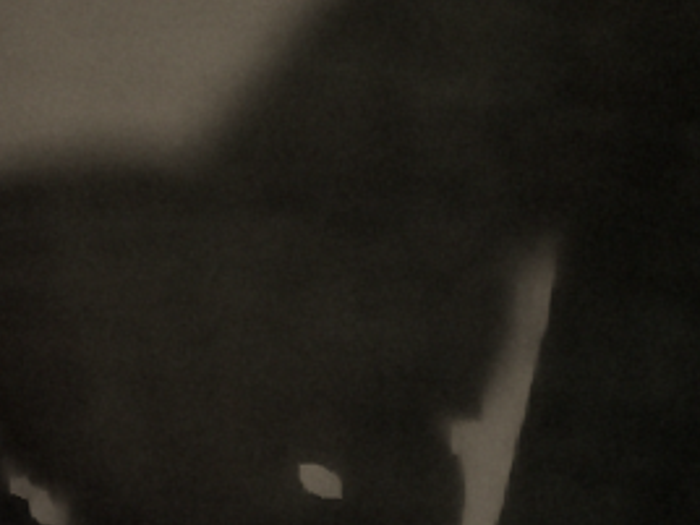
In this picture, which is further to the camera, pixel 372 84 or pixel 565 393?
pixel 565 393

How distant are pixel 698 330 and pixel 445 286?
82 millimetres

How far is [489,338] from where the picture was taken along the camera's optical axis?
0.196 m

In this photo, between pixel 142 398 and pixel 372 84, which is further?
pixel 142 398

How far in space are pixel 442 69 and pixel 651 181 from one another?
6.5 cm

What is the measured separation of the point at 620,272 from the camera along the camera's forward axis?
0.183 metres

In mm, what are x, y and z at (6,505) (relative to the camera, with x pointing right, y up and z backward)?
(-151, -98, -249)

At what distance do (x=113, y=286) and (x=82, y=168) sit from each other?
0.125 ft

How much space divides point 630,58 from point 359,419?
0.137 metres

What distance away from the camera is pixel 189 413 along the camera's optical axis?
0.715 feet

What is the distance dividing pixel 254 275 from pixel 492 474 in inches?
4.18

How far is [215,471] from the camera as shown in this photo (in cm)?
22.8

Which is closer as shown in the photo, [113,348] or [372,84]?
[372,84]

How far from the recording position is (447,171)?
17.6cm

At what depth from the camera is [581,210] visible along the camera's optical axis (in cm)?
17.6

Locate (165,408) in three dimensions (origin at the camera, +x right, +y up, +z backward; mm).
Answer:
(-63, -48, -218)

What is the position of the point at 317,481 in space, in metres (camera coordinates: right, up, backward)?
(-0.012, -0.077, -0.226)

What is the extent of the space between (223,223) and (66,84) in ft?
0.200

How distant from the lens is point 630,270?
18.2cm

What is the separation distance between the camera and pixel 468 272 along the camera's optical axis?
0.615 ft

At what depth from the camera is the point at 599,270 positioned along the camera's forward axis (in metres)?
0.183
